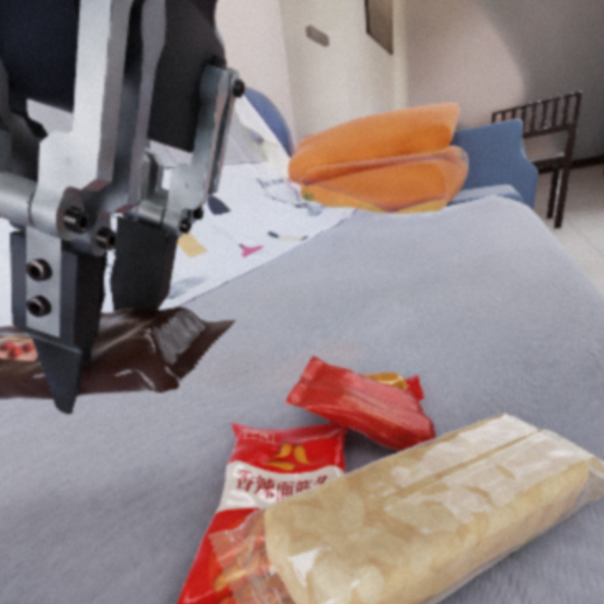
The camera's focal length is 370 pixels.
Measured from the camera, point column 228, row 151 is 1036 mm away.
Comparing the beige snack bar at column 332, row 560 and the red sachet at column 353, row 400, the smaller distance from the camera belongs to the beige snack bar.
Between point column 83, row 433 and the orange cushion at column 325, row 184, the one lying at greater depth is the orange cushion at column 325, row 184.
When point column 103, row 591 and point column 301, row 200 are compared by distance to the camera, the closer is point column 103, row 591.
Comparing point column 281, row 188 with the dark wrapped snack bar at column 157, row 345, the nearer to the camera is the dark wrapped snack bar at column 157, row 345.
